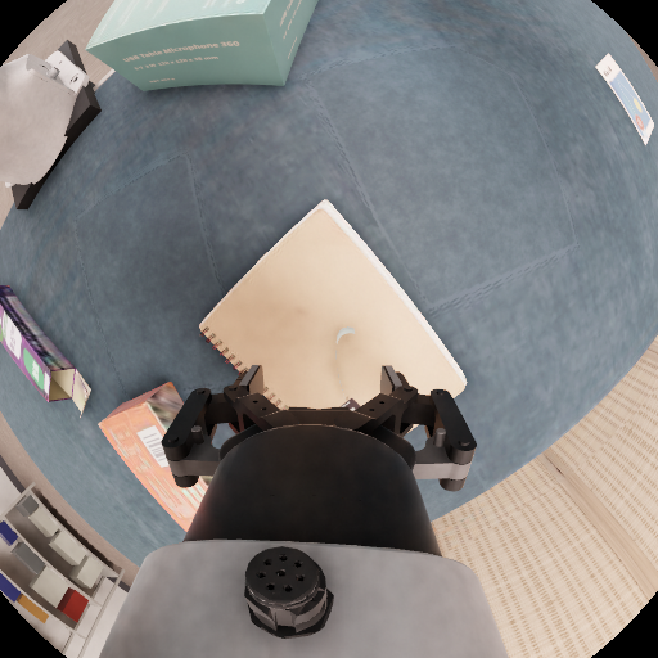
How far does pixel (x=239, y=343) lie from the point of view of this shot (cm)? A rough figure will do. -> 24 centimetres
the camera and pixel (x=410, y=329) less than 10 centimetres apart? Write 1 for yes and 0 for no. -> 0
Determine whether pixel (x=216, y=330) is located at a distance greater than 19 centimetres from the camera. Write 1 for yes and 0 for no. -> 1
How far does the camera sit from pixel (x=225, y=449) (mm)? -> 108 millimetres
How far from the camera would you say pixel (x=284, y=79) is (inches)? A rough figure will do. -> 7 inches
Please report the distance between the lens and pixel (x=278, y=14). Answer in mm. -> 115 millimetres
